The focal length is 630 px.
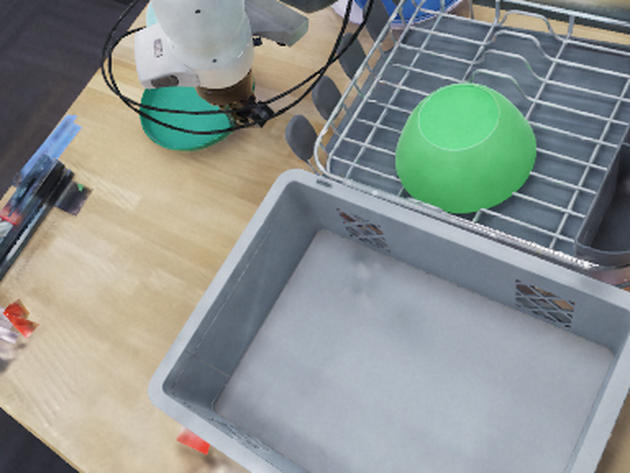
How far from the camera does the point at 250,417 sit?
71.5cm

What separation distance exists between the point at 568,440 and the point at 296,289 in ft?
1.107

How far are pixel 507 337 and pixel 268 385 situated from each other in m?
0.271

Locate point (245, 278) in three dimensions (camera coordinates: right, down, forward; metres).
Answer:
(-0.077, 0.046, 0.694)

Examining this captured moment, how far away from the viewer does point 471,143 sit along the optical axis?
0.651m

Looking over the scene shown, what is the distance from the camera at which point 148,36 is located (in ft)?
2.277

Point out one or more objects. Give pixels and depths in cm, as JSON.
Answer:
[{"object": "grey plastic bin", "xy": [414, 367], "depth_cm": 68.5}, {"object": "bright green bowl", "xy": [455, 132], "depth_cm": 66.3}]

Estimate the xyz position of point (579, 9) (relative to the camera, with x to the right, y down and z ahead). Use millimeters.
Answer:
(305, -262, 730)

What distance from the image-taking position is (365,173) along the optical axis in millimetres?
787

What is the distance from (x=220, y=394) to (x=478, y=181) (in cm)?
37.9

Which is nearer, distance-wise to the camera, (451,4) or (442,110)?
(442,110)

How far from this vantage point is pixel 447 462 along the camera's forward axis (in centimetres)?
63.4

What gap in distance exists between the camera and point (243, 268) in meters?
0.685

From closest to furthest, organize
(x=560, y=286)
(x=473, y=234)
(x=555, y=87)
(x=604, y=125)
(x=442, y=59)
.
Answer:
(x=560, y=286) → (x=473, y=234) → (x=604, y=125) → (x=555, y=87) → (x=442, y=59)

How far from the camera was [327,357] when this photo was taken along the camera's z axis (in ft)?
2.359

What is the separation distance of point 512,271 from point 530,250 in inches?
1.08

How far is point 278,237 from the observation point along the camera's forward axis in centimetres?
72.1

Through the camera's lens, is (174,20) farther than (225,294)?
No
